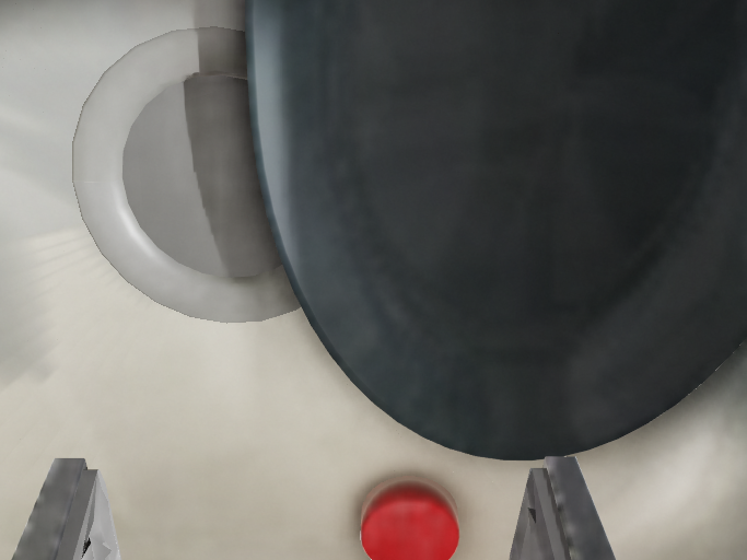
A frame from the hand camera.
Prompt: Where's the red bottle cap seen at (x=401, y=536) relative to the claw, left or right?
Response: Right

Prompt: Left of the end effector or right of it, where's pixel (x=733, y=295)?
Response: Right

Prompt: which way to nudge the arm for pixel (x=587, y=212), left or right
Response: Right

